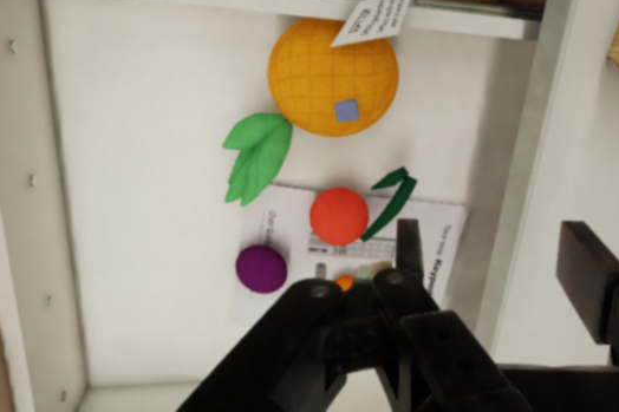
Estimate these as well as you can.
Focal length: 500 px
A gripper closing on the plush plum needs an opening of about 4.7 centimeters.
From the lens, the plush plum is about 43.4 centimeters away.
